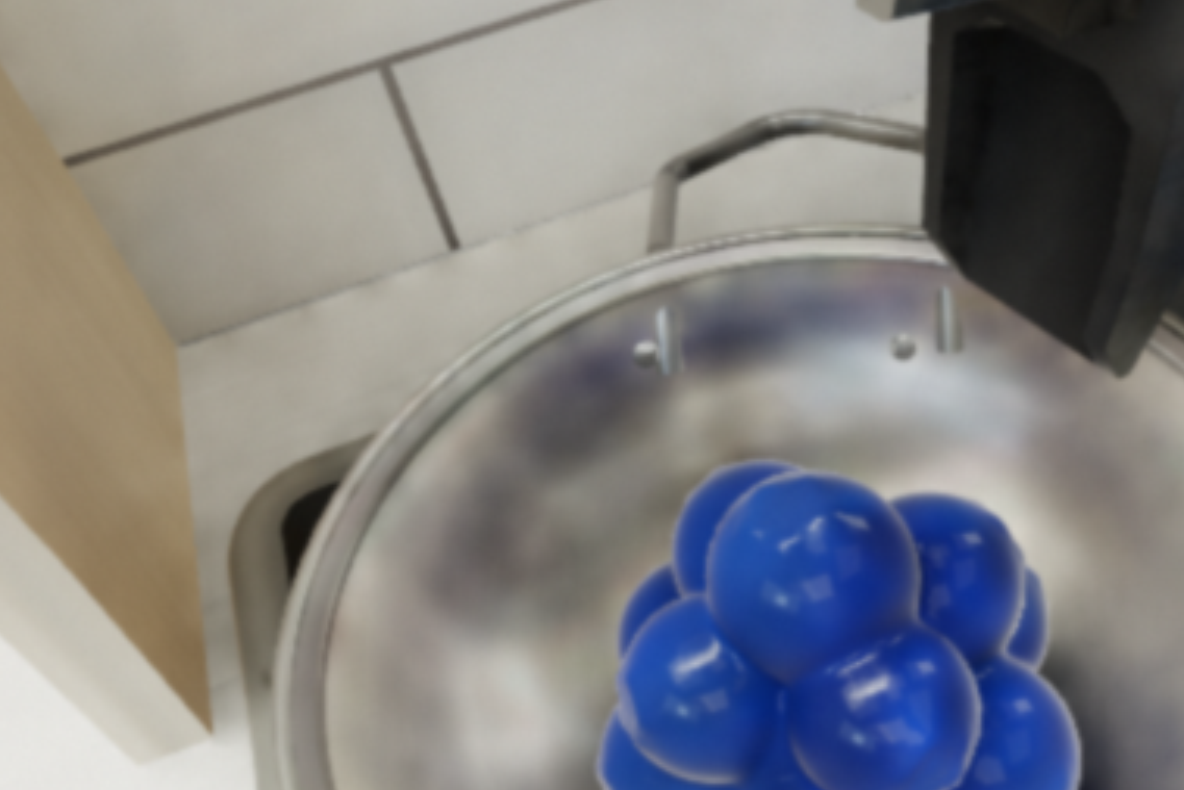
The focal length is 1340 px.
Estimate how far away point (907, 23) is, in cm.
21.5
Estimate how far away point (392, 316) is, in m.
0.207
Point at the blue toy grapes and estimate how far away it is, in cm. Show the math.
Pixel: (810, 694)
Edge pixels: (618, 669), (1080, 756)
Span in pixels = sqrt((1080 - 618)^2 + (756 - 669)^2) = 470 px
True span ≈ 4.3 cm
Distance = focal length * true span / span in pixels = 1340 * 4.3 / 470 = 12.3 cm
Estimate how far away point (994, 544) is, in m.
0.123
